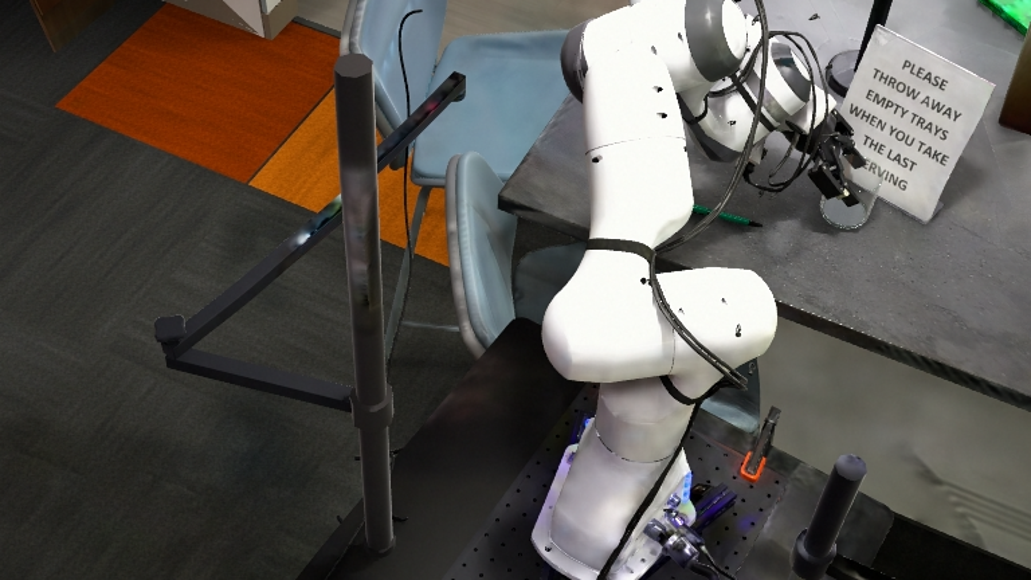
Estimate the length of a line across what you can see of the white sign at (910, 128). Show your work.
Real span ~ 20.5 cm
Opposite edges: (844, 100), (963, 151)
Span in pixels = sqrt((963 - 844)**2 + (151 - 100)**2) = 129 px
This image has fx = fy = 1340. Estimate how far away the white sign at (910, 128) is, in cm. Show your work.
Distance = focal length * real span / span in pixels = 1340 * 20.5 / 129 = 212.9 cm
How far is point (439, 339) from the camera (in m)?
3.171
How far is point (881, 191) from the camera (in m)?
2.146
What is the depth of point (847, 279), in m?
2.041
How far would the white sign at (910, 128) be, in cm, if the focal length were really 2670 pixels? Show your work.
Distance = focal length * real span / span in pixels = 2670 * 20.5 / 129 = 424.3 cm
